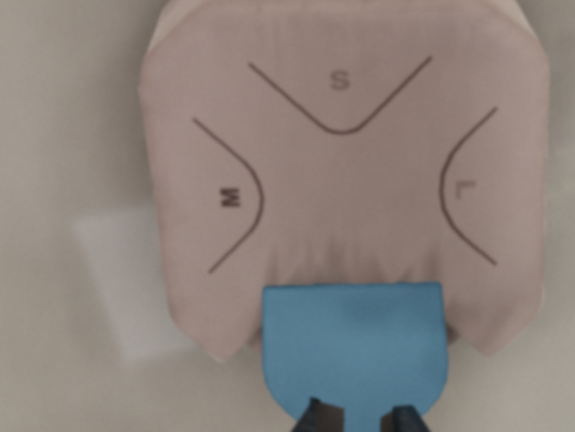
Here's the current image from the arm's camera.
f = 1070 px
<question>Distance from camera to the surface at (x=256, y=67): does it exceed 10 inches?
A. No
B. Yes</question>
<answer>A. No</answer>
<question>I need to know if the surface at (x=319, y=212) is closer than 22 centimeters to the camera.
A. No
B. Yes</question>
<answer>B. Yes</answer>
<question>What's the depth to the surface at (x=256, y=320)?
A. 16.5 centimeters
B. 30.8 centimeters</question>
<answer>A. 16.5 centimeters</answer>
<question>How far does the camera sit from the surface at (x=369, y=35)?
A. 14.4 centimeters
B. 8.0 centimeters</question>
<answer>A. 14.4 centimeters</answer>
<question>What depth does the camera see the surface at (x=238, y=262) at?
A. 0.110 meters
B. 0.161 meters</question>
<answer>B. 0.161 meters</answer>
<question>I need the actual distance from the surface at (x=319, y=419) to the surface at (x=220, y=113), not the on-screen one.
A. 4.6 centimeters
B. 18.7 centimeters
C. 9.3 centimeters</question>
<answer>A. 4.6 centimeters</answer>
